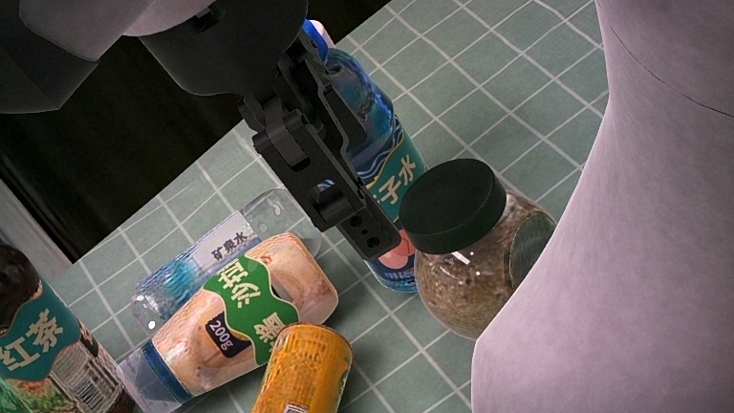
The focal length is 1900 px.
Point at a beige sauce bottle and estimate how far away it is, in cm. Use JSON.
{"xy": [262, 303], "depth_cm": 121.8}
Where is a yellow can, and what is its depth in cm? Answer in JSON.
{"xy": [318, 372], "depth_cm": 115.8}
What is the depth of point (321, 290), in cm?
122.4
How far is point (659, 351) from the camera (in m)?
0.527
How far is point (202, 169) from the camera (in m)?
1.440
